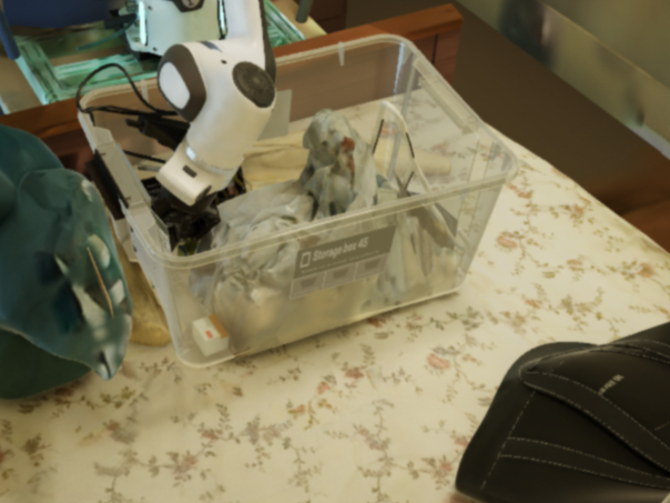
The z-distance from the camera to the spot at (405, 140) is 1.69 metres.
The white hanger at (381, 113) is at a depth of 1.69 metres.
The picture puts the spot at (639, 235) at a depth of 2.06 metres.
In this image, the depth of the spot at (109, 401) is roughly 1.66 metres.
From the viewpoint of this photo, the spot at (87, 463) is 1.58 metres away.
The range from the camera to the spot at (161, 141) is 1.76 metres.
The straight-line distance between the white hanger at (381, 113) and the spot at (405, 140) is 0.05 metres.
